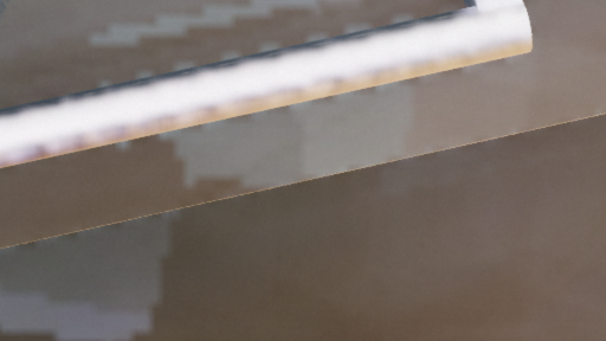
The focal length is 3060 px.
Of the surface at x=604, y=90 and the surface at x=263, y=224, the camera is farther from the surface at x=263, y=224.
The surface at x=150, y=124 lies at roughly eight hundred twenty-four millimetres from the camera.
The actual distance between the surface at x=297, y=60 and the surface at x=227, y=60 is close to nineteen millimetres.
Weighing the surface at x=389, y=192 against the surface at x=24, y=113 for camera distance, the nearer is the surface at x=24, y=113.
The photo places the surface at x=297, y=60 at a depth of eight hundred twenty-eight millimetres.
